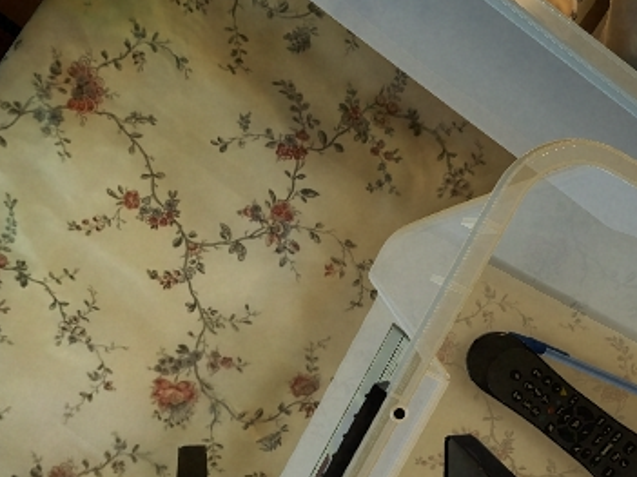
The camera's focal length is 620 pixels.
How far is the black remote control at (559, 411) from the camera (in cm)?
51.9
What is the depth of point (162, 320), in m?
0.511
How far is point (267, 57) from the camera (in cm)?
48.0
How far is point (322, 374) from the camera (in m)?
0.538
